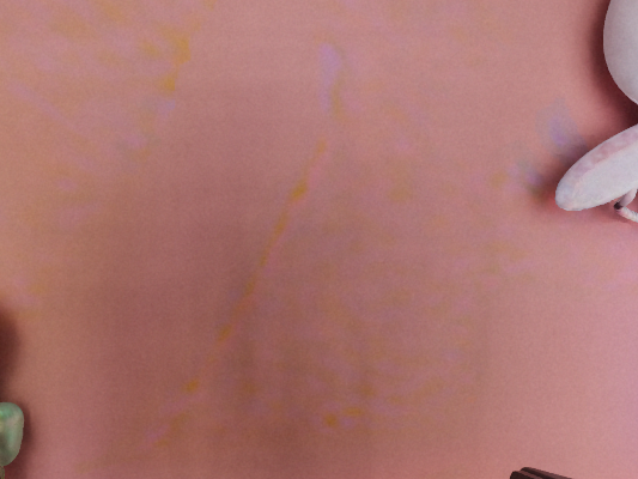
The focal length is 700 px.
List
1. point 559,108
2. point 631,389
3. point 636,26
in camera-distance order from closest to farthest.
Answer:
point 636,26 → point 559,108 → point 631,389

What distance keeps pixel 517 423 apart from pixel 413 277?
0.171 feet

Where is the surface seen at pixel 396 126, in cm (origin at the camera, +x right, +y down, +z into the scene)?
(1.9, -2.8, 17.5)

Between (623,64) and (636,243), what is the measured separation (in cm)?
5.1

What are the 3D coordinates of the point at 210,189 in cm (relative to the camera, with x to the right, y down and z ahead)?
(-2.7, -1.2, 17.5)

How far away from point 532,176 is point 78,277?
0.388 ft

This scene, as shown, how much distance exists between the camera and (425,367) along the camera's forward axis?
0.192 m

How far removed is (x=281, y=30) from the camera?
0.167 metres

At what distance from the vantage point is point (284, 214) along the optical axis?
178 millimetres

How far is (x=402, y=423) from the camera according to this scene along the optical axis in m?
0.196

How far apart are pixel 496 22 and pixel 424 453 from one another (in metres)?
0.115

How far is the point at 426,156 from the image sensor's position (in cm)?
17.8

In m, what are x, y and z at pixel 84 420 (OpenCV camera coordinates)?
(-0.063, 0.049, 0.188)

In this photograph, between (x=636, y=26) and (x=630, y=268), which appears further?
(x=630, y=268)

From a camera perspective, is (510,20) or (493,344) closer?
(510,20)

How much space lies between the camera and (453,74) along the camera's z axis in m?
0.173

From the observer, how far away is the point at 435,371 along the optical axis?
0.193 meters

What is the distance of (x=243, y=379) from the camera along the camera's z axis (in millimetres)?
189

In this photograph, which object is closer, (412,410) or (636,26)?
(636,26)

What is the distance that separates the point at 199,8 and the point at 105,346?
8.9cm

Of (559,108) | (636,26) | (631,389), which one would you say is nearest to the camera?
(636,26)

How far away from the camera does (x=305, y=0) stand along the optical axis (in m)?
0.165

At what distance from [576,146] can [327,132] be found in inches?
2.46
